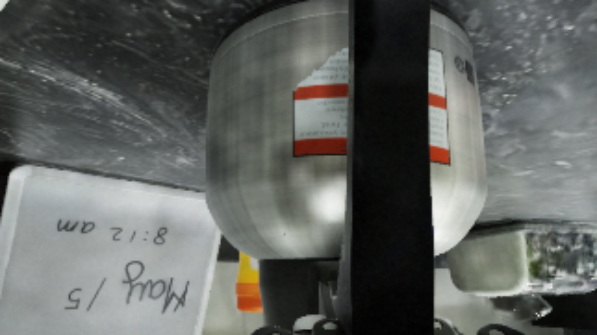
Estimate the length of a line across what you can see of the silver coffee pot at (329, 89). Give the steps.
Physical span ≈ 13.7 cm
Edges: (205, 159), (485, 159)
Span in the image = 485 − 205 = 280 px
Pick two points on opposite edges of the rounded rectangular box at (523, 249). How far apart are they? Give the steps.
Physical span ≈ 17.2 cm
Edges: (523, 220), (523, 296)
Span in the image = 296 − 220 = 76 px
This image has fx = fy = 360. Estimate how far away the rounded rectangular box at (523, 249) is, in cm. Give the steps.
Distance from the camera = focal length × physical span / span in the image = 360 × 17.2 / 76 = 81.5 cm
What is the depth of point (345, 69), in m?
0.15
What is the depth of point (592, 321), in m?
1.53
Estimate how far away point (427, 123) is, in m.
0.11
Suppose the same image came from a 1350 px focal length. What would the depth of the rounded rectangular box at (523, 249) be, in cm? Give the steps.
Distance from the camera = focal length × physical span / span in the image = 1350 × 17.2 / 76 = 305.5 cm
